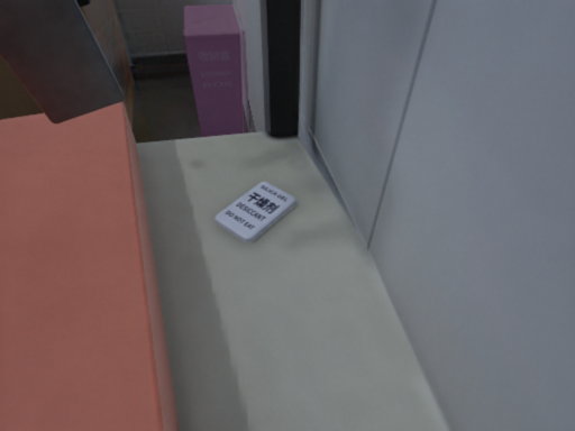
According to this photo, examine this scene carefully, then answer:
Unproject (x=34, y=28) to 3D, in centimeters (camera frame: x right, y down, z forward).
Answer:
(-6.0, -4.5, 9.4)

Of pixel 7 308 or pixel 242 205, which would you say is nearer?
pixel 7 308

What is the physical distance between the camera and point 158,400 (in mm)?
123

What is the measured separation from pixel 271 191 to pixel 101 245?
10.5 centimetres

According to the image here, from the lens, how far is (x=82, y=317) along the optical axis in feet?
0.470

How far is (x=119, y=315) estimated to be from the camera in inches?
5.65

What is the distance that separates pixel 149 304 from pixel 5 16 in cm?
10.2

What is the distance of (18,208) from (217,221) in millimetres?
95

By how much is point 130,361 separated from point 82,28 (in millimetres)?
101

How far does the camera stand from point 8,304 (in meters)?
0.146

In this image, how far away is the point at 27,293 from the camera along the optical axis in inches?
5.91

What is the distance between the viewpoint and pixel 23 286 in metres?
0.152

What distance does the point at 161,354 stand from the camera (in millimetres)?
150

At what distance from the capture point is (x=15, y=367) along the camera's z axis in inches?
5.10

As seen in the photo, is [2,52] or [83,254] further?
[83,254]

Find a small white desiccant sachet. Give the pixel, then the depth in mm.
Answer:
[272, 201], 234 mm

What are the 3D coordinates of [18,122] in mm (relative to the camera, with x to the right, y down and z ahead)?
(-161, -56, 236)

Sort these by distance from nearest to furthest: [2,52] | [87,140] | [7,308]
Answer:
1. [2,52]
2. [7,308]
3. [87,140]
